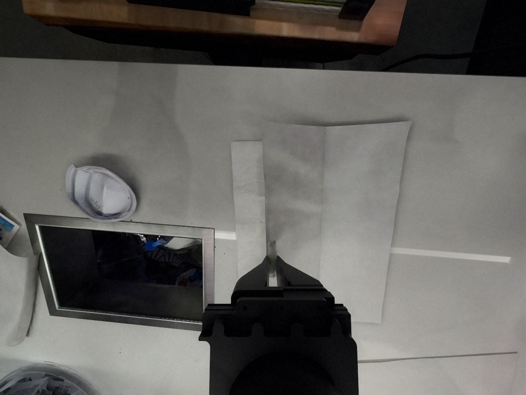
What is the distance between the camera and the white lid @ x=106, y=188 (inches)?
About 9.2 in
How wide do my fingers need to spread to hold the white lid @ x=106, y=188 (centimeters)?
About 9.5 cm
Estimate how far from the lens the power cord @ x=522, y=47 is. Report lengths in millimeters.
About 268 mm
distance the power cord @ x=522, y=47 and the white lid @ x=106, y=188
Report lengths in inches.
About 25.0 in
